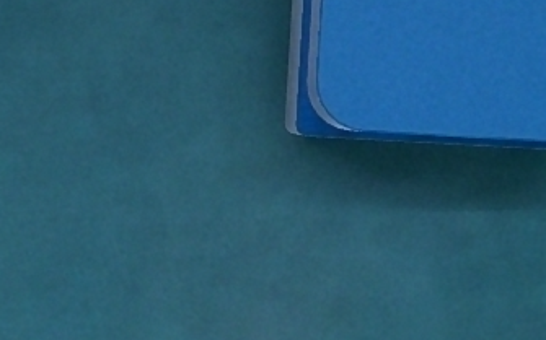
Estimate the distance that separates the point at 525,335 and the point at 414,54. [centimetres] Return JSON.
=> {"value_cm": 9.3}
Estimate the distance that separates the point at 540,179 and the point at 95,111. [centimetres] Return JSON.
=> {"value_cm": 10.2}
Estimate the distance that separates the point at 334,87 and the point at 541,283. [centimetres] Return JSON.
=> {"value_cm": 9.1}
How much farther from the camera is the point at 95,111 than the point at 483,72, in centimetres? Return JSON.
=> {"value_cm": 5.7}
Tell me whether the point at 540,179 is closer to the camera than the point at 414,54. Return JSON.
=> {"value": false}
So how far away from us is the point at 334,87 in this picture, in centimetres? Return JSON.
=> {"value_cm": 21.8}
How far does the camera sit from the point at 541,283, in centimetres? Return JSON.
=> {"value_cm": 28.2}
